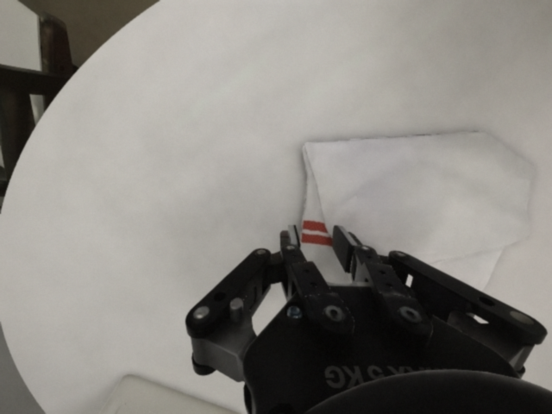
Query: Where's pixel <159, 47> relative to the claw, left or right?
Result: Left
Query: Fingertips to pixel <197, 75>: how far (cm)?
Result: 16.7 cm
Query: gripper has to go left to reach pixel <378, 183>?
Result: No
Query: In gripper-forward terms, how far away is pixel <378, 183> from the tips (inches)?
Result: 1.0 in
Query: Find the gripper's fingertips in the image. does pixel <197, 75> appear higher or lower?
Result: Higher
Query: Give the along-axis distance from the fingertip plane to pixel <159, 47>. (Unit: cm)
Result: 3.4 cm
